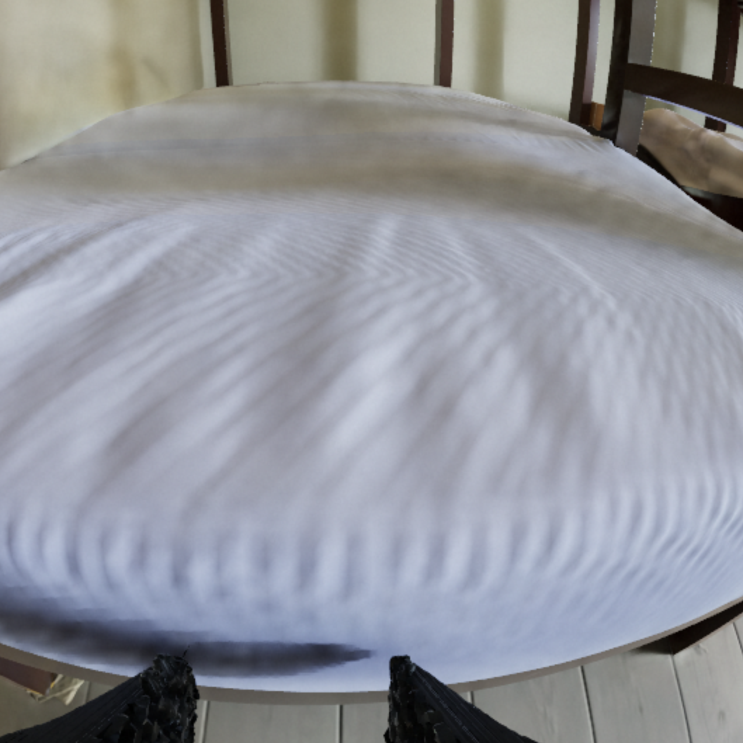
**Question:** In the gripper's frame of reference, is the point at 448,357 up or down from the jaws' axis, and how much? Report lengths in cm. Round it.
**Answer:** 6 centimeters up

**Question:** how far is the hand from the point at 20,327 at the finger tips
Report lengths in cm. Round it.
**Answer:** approx. 11 centimeters

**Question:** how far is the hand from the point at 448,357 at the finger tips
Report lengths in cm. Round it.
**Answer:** approx. 8 centimeters

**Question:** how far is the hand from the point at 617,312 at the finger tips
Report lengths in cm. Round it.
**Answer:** approx. 13 centimeters

